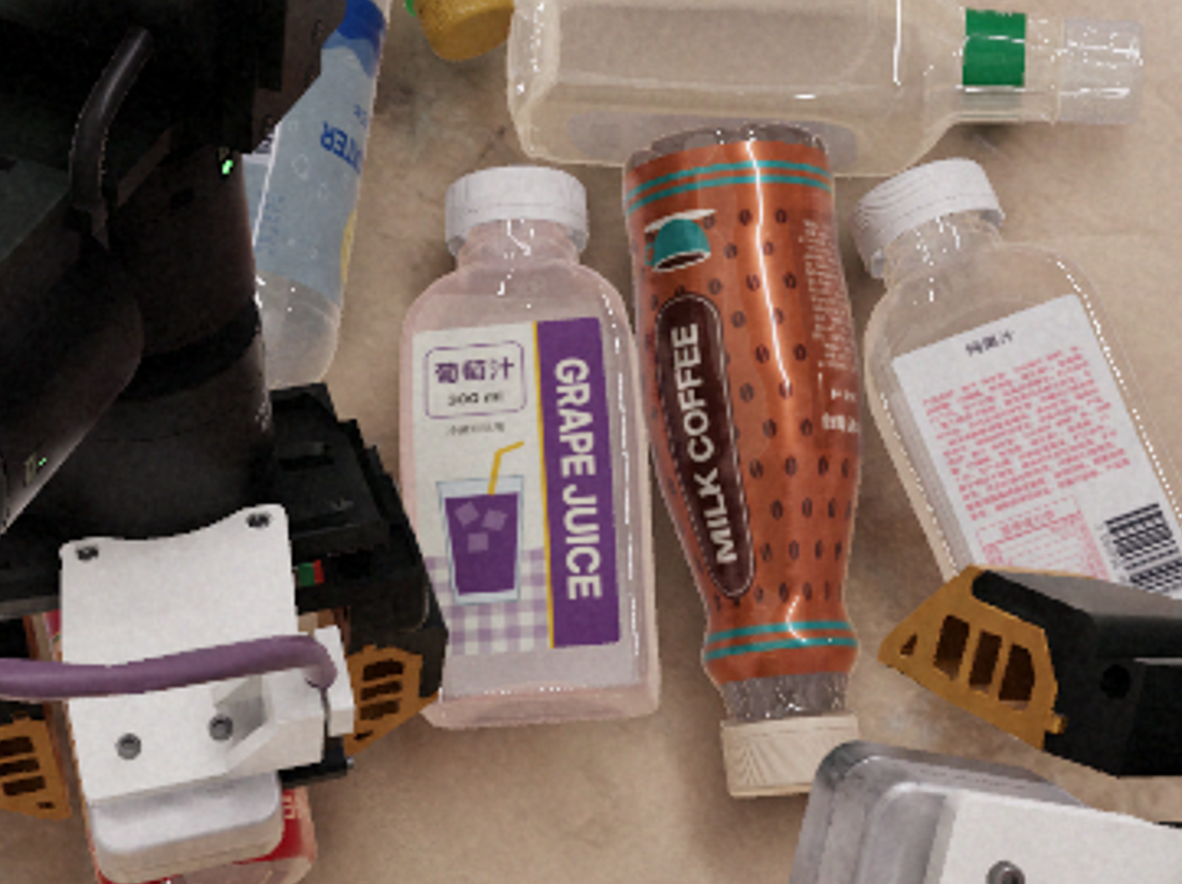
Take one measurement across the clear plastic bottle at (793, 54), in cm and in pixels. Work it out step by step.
Real size ≈ 15.8 cm
Edges: (508, 43), (1076, 66)
Size in the image = √((1076 − 508)² + (66 − 43)²) = 568 px
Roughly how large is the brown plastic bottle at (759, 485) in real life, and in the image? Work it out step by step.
Real size ≈ 16.0 cm
Edges: (724, 127), (784, 732)
Size in the image = √((784 − 724)² + (732 − 127)²) = 608 px
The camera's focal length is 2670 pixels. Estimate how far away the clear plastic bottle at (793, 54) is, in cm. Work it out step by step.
Depth = focal length × real size ÷ size in the image = 2670 × 15.8 ÷ 568 = 74.3 cm
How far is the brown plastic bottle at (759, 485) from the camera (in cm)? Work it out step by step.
Depth = focal length × real size ÷ size in the image = 2670 × 16.0 ÷ 608 = 70.3 cm
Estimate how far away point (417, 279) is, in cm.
78.5
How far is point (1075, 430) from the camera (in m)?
0.700
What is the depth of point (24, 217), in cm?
51.8
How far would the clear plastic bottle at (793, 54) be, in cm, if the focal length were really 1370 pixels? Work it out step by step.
Depth = focal length × real size ÷ size in the image = 1370 × 15.8 ÷ 568 = 38.1 cm
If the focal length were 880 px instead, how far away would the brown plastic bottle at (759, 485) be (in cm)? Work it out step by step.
Depth = focal length × real size ÷ size in the image = 880 × 16.0 ÷ 608 = 23.2 cm
